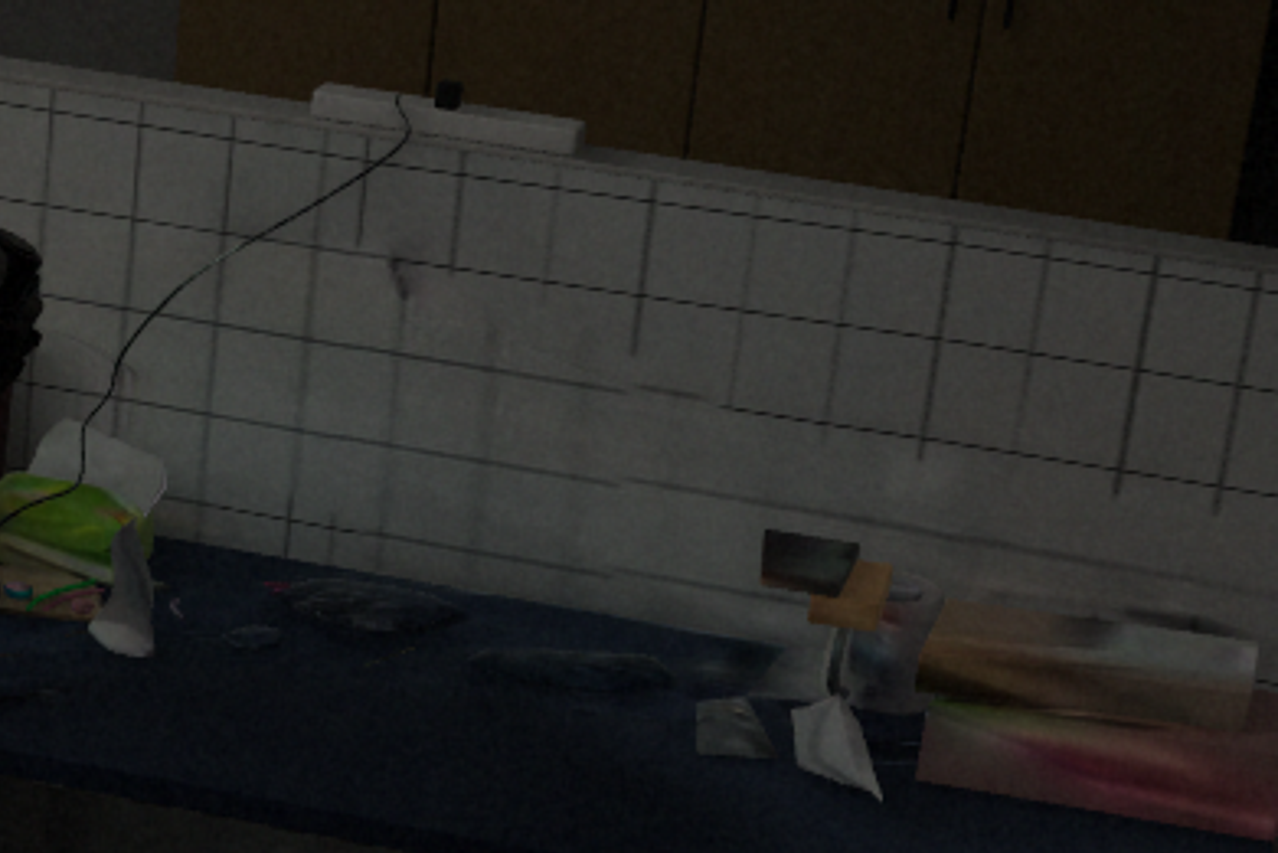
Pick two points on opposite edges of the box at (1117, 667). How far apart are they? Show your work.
True size ~ 30.6 cm
Edges: (925, 644), (1251, 684)
Apparent size = sqrt((1251 - 925)**2 + (684 - 644)**2) = 328 px
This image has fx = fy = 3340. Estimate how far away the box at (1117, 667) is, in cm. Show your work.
Distance = focal length * true size / apparent size = 3340 * 30.6 / 328 = 311.6 cm
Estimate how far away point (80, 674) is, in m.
3.21
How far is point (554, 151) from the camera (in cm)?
338.7
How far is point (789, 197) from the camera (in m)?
3.33
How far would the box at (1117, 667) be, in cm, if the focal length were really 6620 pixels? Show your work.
Distance = focal length * true size / apparent size = 6620 * 30.6 / 328 = 617.6 cm
